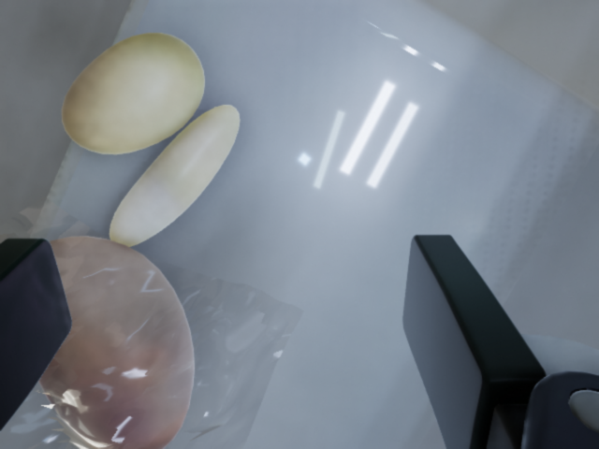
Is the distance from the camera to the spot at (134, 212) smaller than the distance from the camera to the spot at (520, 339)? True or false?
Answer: false
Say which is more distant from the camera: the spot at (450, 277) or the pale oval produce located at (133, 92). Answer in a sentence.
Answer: The pale oval produce located at (133, 92) is more distant.
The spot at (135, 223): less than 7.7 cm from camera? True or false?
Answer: false
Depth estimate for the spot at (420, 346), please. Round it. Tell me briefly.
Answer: Roughly 8 cm.
